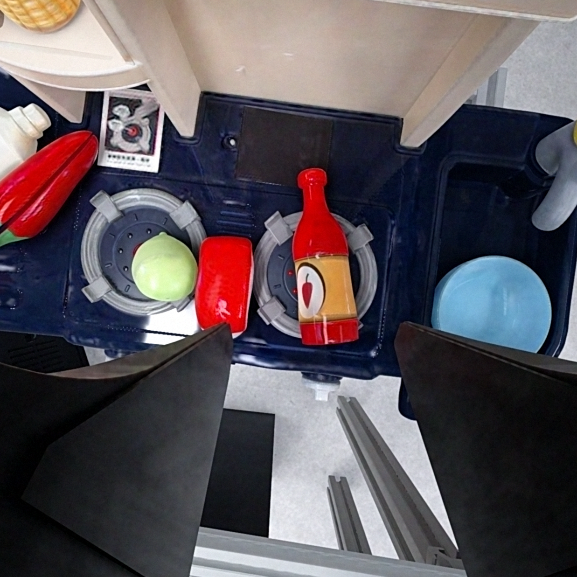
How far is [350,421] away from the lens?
2.022ft

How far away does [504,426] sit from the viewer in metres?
0.067

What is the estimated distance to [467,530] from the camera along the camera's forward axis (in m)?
0.082

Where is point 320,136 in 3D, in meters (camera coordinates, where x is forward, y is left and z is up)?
(0.235, -0.020, 0.097)

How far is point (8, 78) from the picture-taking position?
9.19 inches

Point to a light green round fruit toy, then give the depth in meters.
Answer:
(171, 269), 0.194 meters

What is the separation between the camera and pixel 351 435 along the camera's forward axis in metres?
0.620

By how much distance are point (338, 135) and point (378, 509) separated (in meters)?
0.401

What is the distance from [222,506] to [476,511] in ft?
1.360

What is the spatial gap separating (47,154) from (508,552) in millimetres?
255

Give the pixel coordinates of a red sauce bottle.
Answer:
[332,275]

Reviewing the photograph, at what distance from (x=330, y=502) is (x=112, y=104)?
0.732 meters

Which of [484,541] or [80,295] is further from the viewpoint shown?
[80,295]

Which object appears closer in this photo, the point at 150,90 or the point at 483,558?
the point at 483,558

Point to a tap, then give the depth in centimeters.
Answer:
(569, 163), 20.0 centimeters

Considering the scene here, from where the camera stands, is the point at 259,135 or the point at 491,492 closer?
the point at 491,492

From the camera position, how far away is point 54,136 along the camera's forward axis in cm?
23.4

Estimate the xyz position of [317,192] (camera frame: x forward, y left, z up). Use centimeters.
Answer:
(21.1, -1.7, 5.5)

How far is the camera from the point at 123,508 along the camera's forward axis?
0.049 metres

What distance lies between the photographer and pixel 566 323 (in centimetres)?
23.9
